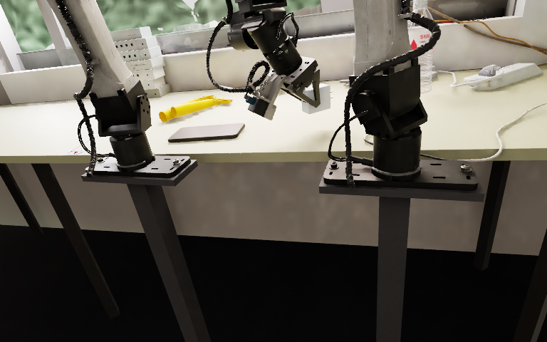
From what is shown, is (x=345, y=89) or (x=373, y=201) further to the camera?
(x=373, y=201)

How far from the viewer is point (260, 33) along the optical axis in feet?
1.853

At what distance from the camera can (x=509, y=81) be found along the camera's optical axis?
2.722 ft

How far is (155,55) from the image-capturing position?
1.217m

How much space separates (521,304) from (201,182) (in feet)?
4.259

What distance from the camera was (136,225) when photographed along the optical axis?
1.749 m

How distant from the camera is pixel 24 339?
48.44 inches

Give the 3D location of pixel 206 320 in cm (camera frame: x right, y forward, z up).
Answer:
(-24.8, 120.3, -55.0)

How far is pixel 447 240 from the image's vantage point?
1.341m

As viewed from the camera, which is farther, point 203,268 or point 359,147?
point 203,268

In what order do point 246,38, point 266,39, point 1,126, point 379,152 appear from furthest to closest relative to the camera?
point 1,126 → point 246,38 → point 266,39 → point 379,152

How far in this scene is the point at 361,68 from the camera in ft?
1.358

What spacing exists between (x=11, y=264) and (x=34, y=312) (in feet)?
1.566

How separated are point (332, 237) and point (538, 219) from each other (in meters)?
0.772

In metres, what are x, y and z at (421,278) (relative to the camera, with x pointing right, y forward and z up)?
(0.566, 1.250, -0.410)

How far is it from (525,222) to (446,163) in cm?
105.2

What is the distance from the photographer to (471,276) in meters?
1.229
